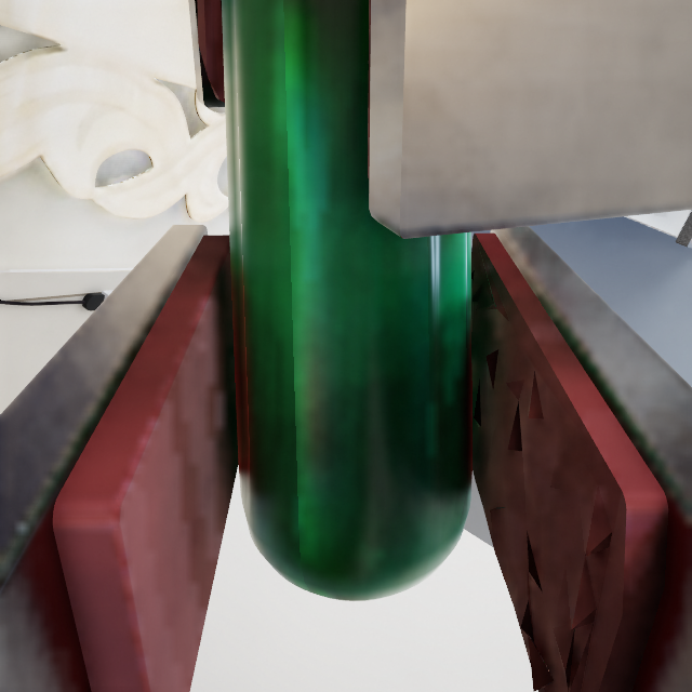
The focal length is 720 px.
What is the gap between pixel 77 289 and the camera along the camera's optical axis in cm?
138.5

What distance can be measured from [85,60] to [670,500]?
0.935 ft

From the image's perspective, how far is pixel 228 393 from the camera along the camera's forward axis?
0.215 feet

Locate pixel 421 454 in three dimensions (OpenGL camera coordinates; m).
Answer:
(0.006, -0.009, -0.059)

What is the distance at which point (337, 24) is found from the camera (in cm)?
4.5

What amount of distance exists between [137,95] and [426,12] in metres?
0.294

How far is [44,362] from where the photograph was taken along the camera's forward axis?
140.5 centimetres

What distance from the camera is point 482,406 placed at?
6.5 cm

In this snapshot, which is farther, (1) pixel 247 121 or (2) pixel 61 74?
(2) pixel 61 74

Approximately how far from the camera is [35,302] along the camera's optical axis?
1.310m

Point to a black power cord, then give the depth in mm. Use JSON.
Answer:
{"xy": [93, 302], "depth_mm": 1413}

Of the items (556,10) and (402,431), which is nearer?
(556,10)

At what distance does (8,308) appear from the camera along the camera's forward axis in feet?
4.166

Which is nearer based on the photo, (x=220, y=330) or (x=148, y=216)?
(x=220, y=330)

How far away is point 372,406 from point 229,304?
0.019m

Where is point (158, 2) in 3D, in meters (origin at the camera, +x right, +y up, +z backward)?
(-0.074, 0.135, -0.281)

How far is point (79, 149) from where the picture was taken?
283 mm
